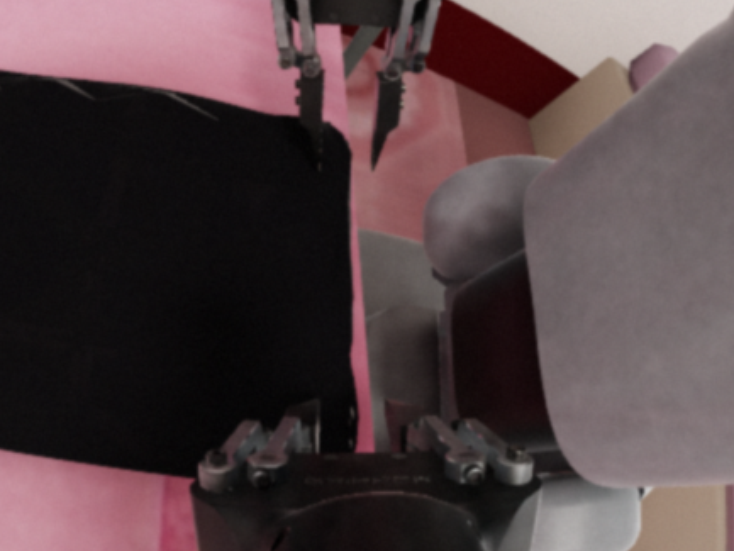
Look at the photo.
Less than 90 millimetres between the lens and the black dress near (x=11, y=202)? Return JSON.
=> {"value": false}
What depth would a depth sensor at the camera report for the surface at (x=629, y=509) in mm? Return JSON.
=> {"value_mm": 229}
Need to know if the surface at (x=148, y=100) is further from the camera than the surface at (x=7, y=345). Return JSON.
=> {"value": true}
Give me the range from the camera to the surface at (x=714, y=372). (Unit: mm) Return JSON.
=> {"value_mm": 124}
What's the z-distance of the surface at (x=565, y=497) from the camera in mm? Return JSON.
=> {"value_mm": 225}
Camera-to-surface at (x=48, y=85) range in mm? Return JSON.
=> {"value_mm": 227}
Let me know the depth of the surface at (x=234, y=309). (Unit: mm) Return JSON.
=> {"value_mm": 234}
